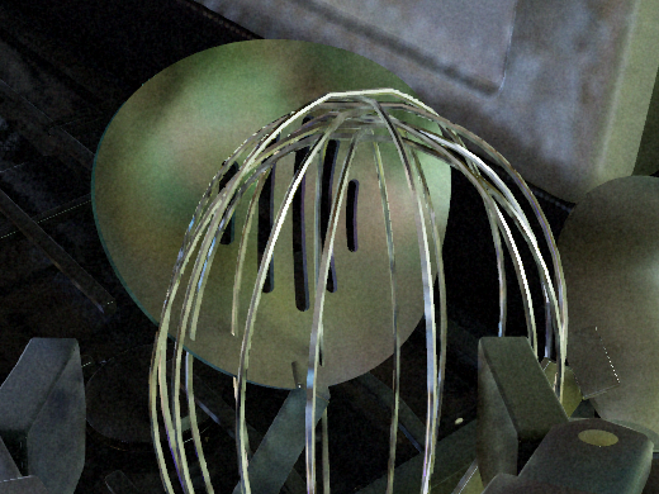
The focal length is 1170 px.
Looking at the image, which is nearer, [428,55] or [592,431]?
[592,431]

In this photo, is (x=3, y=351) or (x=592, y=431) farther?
(x=3, y=351)

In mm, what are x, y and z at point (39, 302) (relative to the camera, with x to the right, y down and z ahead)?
(-168, 32, 677)

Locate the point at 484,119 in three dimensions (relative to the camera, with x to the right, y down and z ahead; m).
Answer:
(0.064, -0.052, 0.482)

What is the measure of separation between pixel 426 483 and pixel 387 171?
0.134 metres

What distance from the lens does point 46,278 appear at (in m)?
0.697

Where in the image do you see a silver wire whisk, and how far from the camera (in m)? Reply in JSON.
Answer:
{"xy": [434, 419], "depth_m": 0.195}

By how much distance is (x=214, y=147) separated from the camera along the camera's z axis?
0.277m

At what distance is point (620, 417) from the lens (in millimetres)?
230

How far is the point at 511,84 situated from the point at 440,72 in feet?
0.138

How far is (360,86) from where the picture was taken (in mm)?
311

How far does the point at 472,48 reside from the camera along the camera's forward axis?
0.484 m

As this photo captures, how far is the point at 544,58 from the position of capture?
449 millimetres

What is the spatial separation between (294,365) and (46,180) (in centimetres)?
55.9

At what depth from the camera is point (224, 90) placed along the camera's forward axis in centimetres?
28.1

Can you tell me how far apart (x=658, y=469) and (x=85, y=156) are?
0.596 m

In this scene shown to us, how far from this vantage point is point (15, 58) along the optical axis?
880 mm

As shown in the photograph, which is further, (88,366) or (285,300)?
(88,366)
